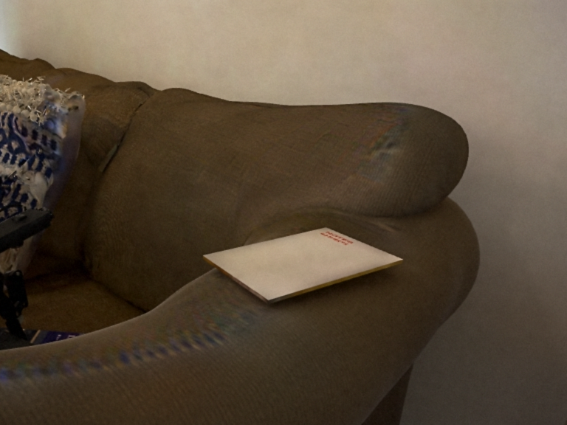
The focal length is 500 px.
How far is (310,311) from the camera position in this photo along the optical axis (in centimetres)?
48.4

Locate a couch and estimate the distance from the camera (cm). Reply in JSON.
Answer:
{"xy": [151, 181], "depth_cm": 92.0}

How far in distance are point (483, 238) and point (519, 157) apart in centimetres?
16.2

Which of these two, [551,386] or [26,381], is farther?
[551,386]

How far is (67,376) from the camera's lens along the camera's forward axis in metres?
0.333

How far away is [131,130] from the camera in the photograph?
1.042 metres

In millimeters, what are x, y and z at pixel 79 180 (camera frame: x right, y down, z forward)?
(-482, -76, 1152)

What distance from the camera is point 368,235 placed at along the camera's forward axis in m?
0.678

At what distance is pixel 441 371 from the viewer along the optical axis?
1.070 m

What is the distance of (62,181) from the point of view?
1065 millimetres

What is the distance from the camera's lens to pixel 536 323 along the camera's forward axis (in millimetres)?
941

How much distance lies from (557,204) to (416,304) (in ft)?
1.496

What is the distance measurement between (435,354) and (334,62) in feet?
2.156

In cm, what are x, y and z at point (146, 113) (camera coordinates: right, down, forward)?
(-28.7, -20.8, 103.0)

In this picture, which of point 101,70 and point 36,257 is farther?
point 101,70

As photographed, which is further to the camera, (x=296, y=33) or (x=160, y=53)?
(x=160, y=53)

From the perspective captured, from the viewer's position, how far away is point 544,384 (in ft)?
3.116

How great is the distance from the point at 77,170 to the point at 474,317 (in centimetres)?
92.3
